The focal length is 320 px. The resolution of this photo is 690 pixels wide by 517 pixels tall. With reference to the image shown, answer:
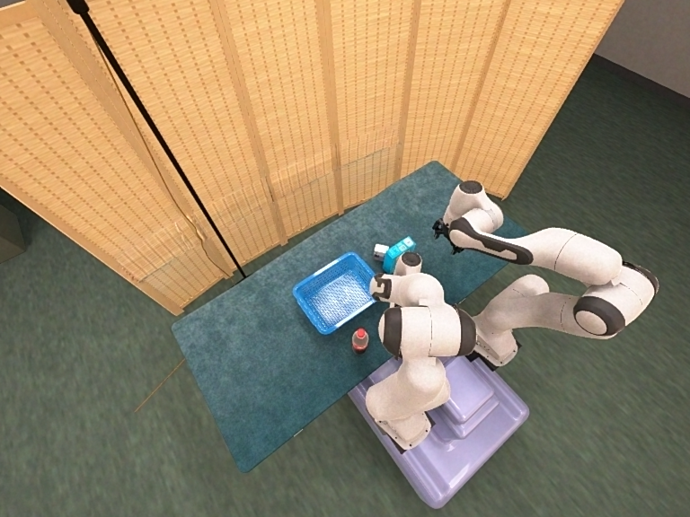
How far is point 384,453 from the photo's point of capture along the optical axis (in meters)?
1.806

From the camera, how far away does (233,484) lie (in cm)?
174.4

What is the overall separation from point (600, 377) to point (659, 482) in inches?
21.51

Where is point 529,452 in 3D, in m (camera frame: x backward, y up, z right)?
(-1.800, -1.090, 1.035)

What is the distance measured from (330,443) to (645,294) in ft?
5.432

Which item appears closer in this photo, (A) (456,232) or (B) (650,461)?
(A) (456,232)

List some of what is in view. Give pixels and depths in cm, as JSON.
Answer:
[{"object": "blue basket", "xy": [310, 309], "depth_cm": 146.3}]

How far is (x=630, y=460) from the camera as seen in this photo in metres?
1.775

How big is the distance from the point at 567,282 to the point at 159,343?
287.4 centimetres

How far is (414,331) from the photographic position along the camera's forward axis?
0.695m

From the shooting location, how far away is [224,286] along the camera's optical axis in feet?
7.664

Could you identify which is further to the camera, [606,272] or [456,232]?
[456,232]

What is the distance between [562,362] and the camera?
204.3cm

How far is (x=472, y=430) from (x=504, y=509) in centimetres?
81.3

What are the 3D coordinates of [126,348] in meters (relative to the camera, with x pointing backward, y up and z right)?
(-2.119, -0.596, -1.444)

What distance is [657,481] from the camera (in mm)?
1727

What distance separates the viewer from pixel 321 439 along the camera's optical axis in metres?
1.845

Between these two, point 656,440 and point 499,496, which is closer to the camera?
point 499,496
